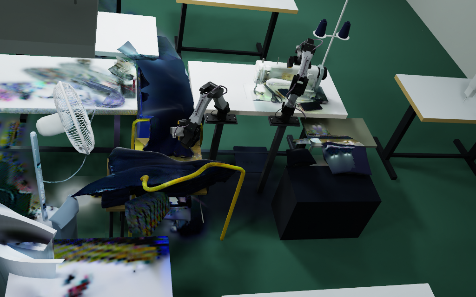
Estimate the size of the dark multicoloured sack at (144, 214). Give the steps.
True size ≈ 24.2 cm
Edge pixels: (126, 219), (170, 209)
Apparent size = sqrt((170 - 126)^2 + (219 - 209)^2) = 45 px
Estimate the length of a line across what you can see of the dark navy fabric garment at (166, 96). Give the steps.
True size ≈ 29.5 cm
Edge pixels: (147, 98), (191, 94)
Apparent size = sqrt((191 - 147)^2 + (98 - 94)^2) = 44 px
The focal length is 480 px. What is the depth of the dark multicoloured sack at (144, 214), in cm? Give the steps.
Distance = focal length * true size / apparent size = 480 * 24.2 / 45 = 258.1 cm
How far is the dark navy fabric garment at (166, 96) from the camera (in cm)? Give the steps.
Distance = focal length * true size / apparent size = 480 * 29.5 / 44 = 321.8 cm
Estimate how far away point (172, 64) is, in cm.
342.5
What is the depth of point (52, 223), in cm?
245.1
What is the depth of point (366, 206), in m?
3.282
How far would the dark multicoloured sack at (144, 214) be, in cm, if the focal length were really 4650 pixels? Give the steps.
Distance = focal length * true size / apparent size = 4650 * 24.2 / 45 = 2500.7 cm
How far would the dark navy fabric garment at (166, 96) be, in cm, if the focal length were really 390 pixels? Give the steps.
Distance = focal length * true size / apparent size = 390 * 29.5 / 44 = 261.5 cm
